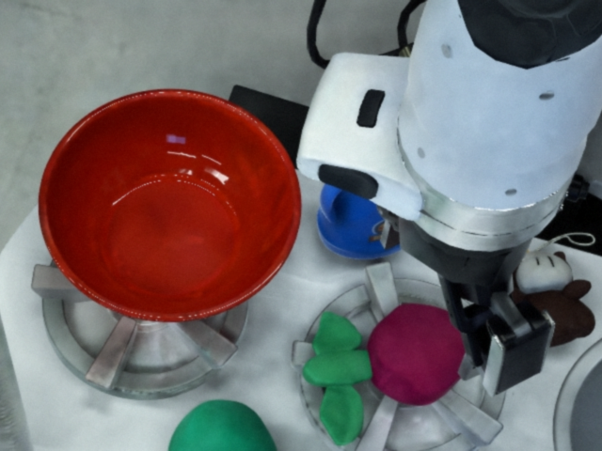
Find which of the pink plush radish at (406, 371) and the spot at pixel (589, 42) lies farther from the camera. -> the pink plush radish at (406, 371)
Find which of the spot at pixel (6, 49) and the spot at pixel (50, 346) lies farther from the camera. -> the spot at pixel (6, 49)
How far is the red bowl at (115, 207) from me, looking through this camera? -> 43.2 inches
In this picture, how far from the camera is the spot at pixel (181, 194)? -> 43.5 inches
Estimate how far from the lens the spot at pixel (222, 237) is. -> 43.0 inches
